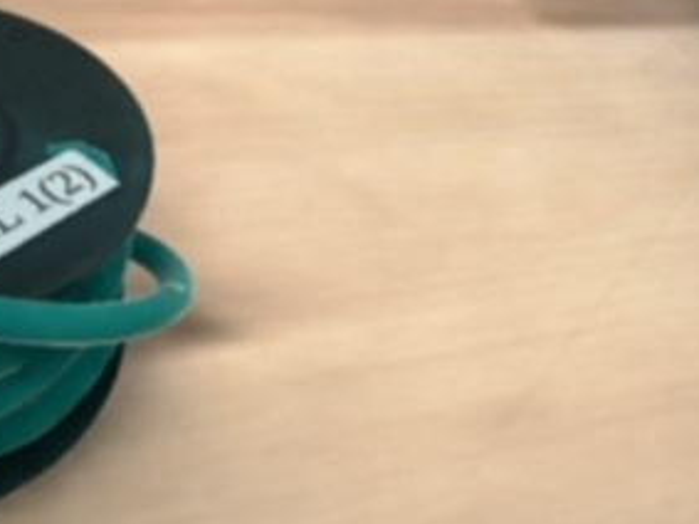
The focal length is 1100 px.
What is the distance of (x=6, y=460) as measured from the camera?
0.157 metres

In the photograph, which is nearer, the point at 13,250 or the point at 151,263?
the point at 13,250

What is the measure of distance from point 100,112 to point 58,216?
0.023 meters

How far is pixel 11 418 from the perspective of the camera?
0.157 m

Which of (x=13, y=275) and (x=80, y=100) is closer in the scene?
(x=13, y=275)

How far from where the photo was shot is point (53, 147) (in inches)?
5.89

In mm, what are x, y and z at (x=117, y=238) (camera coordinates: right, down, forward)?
(-30, -3, 141)

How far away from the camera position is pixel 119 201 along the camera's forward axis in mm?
145

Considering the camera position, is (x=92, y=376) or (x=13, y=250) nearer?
(x=13, y=250)

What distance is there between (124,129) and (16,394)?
0.134ft

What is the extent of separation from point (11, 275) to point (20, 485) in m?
0.038

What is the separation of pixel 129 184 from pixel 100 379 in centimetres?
3.7

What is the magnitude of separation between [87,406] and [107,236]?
37 mm

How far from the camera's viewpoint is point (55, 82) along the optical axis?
16.0cm

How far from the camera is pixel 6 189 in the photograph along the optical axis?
14.2cm

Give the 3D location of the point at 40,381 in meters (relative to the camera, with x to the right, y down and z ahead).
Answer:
(-0.038, 0.014, 0.137)

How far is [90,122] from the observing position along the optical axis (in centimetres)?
15.5

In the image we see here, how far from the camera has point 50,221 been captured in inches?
5.49

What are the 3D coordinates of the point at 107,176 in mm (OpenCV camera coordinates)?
(-33, -11, 148)

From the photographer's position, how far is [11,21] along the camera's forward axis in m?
0.167
